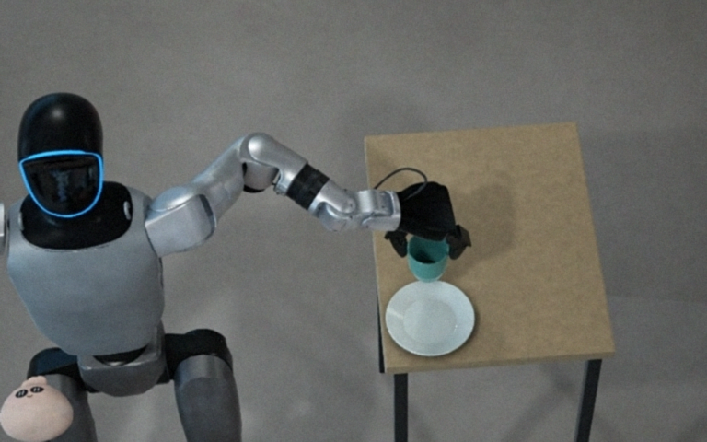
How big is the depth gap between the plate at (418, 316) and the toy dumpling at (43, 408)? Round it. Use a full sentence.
The extra depth of the plate at (418, 316) over the toy dumpling at (43, 408) is 0.4 m.
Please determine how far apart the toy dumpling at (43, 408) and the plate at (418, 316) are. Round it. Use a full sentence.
distance from the toy dumpling at (43, 408) to the plate at (418, 316) is roughly 0.7 m
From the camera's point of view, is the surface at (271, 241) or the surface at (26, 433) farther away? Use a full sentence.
Out of the surface at (26, 433) and the surface at (271, 241), the one further from the camera is the surface at (271, 241).
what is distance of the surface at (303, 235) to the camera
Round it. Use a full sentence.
The camera depth at the surface at (303, 235) is 3.9 m.
